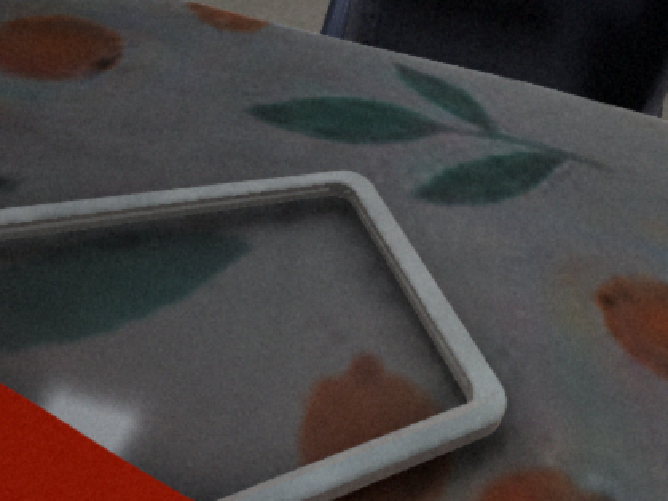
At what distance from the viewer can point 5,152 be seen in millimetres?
123

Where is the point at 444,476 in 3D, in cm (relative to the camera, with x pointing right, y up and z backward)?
(1.6, -2.9, -8.9)

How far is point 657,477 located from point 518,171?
7.4 centimetres

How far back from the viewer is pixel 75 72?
14.5cm

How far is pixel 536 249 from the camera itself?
12.5cm

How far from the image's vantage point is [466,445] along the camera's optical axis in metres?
0.092

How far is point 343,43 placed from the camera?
178 mm

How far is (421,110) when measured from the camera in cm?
15.8

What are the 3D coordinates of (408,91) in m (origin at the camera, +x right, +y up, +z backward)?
(0.021, 0.043, -0.164)

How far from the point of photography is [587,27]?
0.327 metres

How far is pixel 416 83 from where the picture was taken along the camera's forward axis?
0.552 feet

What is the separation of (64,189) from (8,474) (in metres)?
0.058

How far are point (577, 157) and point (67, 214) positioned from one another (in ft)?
0.378

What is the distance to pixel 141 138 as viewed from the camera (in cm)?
13.2

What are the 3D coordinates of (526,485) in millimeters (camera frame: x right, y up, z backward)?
(28, -31, -89)
